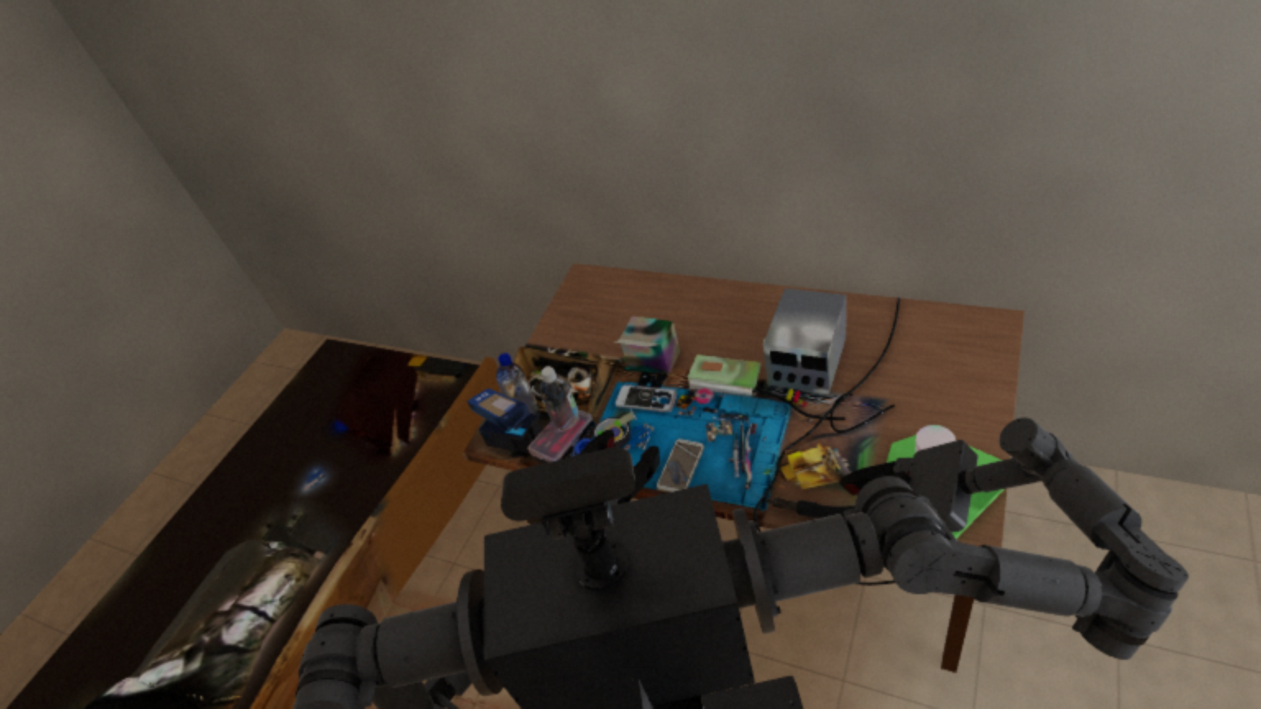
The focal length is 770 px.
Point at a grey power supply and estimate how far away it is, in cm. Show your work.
Location: (811, 315)
Endpoints: (797, 403), (810, 290)
Size in pixels = √((810 - 797)² + (403 - 290)²) = 114 px
Physical size ≈ 28.9 cm
Distance = focal length · physical size / size in pixels = 770 · 28.9 / 114 = 195.2 cm
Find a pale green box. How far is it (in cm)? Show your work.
Location: (705, 368)
Endpoints: (691, 367), (758, 375)
Size in pixels = √((758 - 691)² + (375 - 367)²) = 67 px
Physical size ≈ 17.3 cm
Distance = focal length · physical size / size in pixels = 770 · 17.3 / 67 = 198.8 cm
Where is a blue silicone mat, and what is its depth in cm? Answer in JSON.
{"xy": [678, 427], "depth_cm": 190.7}
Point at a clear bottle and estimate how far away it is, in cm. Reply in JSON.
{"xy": [557, 396], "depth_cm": 183.3}
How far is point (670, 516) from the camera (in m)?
1.028
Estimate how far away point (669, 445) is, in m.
1.874
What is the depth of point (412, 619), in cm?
105.4
